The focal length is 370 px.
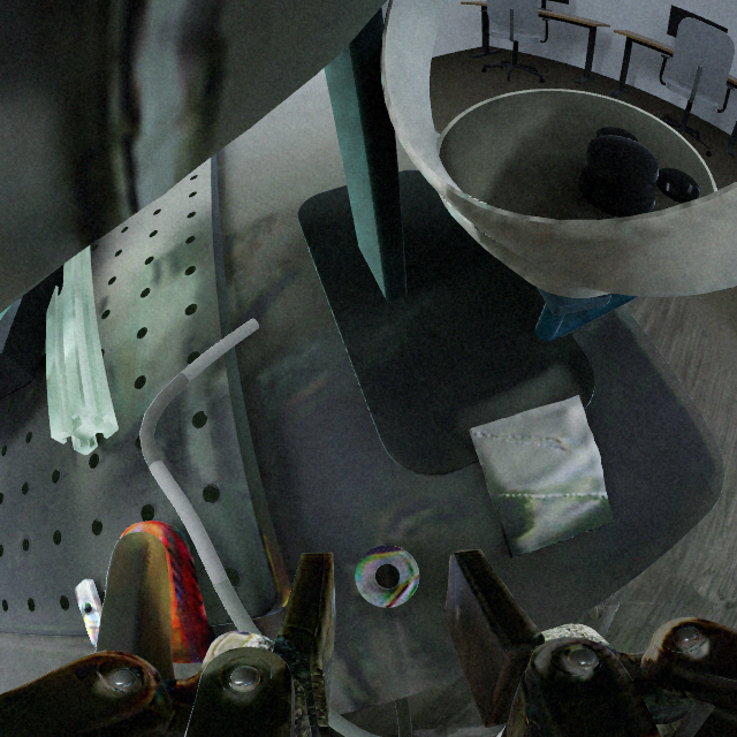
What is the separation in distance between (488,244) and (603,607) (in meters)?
1.010

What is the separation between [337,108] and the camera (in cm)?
9.5

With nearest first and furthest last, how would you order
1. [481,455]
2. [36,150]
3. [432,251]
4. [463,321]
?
[36,150], [481,455], [463,321], [432,251]

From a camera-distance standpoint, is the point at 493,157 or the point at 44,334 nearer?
the point at 493,157

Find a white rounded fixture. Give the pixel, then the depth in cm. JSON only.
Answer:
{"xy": [587, 204], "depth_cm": 5.5}

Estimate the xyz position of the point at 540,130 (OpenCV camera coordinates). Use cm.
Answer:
(4.0, -5.5, 6.6)

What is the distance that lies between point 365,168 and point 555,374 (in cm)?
9.2

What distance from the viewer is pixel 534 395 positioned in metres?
0.115

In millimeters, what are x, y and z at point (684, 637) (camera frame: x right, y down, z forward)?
(45, 38, 28)

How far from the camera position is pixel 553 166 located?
61mm

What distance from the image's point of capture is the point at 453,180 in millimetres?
67

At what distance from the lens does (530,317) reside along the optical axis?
13.1cm

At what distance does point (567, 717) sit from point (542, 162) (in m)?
0.091

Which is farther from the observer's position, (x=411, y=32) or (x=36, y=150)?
(x=411, y=32)

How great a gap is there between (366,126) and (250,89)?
0.234ft

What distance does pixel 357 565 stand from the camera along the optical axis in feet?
0.315

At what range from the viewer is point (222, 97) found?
0.020 meters

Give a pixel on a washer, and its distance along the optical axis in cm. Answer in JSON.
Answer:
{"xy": [385, 594], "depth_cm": 9.1}

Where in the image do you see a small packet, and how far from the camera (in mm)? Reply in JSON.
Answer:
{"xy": [567, 478], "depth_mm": 99}

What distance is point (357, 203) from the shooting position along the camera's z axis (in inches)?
4.90
